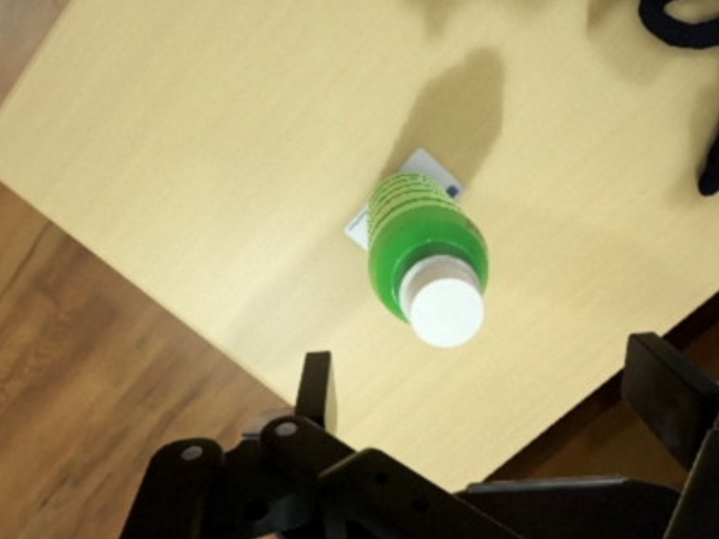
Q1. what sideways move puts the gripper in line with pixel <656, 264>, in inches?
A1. Right by 8.0 in.

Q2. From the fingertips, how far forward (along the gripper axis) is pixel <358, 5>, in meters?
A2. ~0.261 m.

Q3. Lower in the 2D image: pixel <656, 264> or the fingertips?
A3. The fingertips.

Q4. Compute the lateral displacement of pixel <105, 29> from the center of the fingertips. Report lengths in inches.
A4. Left by 8.1 in.

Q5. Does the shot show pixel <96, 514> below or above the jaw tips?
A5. Below.

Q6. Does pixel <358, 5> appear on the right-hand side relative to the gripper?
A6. No.

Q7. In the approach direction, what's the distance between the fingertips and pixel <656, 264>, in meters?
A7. ~0.259 m.

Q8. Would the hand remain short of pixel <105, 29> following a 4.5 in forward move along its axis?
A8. Yes.

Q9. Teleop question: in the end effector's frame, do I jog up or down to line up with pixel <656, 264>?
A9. Down.

